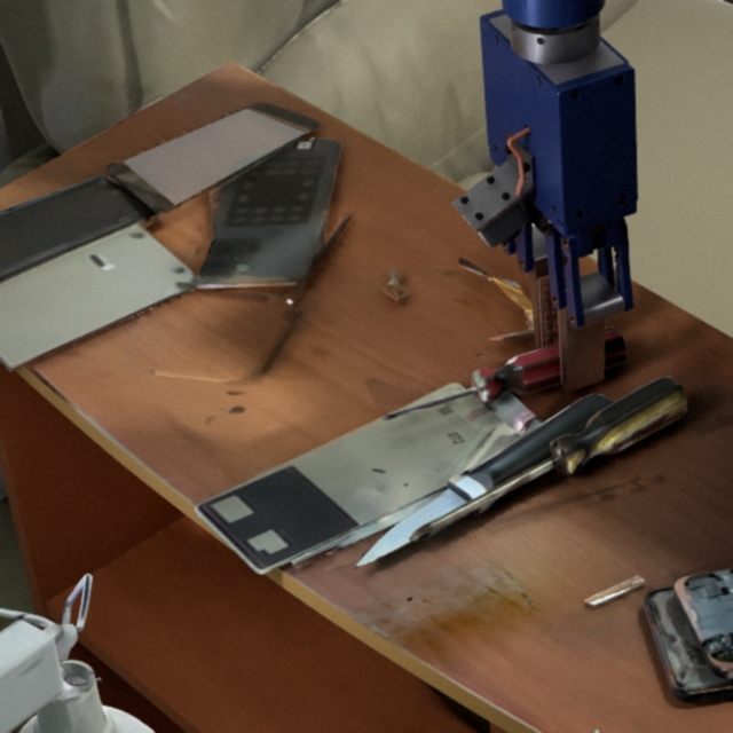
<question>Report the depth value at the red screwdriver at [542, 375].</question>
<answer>127 centimetres</answer>
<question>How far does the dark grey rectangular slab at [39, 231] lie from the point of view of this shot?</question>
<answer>143 centimetres</answer>
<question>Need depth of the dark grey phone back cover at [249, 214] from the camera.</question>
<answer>142 centimetres</answer>
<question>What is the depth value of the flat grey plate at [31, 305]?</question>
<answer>137 centimetres</answer>
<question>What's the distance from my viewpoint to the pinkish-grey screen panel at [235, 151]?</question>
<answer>147 centimetres</answer>
